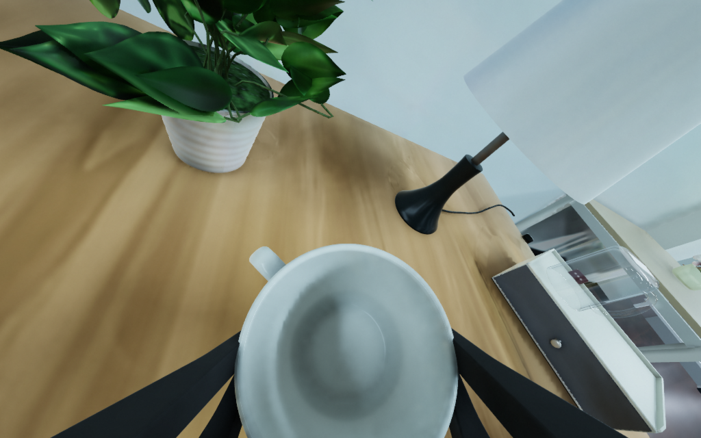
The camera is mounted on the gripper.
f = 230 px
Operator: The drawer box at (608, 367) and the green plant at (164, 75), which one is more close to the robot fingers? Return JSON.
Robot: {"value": "green plant"}
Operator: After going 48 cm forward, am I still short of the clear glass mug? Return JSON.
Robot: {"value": false}
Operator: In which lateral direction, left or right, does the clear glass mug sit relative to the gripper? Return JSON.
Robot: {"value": "right"}
